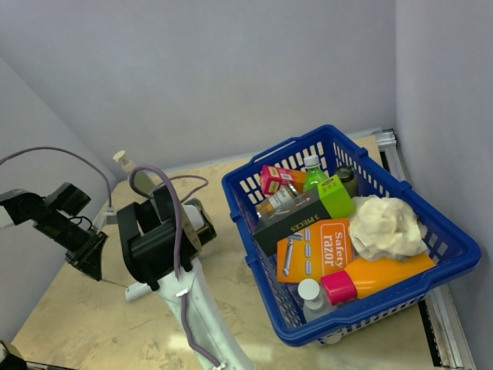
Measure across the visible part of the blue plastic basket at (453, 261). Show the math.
True span ~ 28.9 cm
Edge pixels: (249, 267), (414, 192)
Span in the image = sqrt((414 - 249)**2 + (267 - 192)**2) = 181 px
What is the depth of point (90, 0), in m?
0.747
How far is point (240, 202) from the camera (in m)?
0.635
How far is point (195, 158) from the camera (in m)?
1.123
